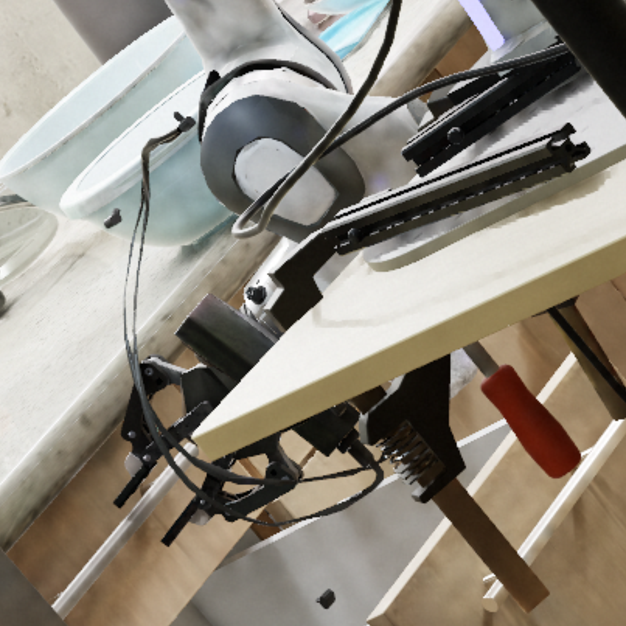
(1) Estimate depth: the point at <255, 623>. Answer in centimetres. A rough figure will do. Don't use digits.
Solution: three hundred twenty centimetres
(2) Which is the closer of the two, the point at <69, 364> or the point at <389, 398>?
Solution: the point at <389, 398>
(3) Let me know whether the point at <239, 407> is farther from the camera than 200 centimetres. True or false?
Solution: true
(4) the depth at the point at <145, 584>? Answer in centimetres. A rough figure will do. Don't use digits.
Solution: three hundred six centimetres
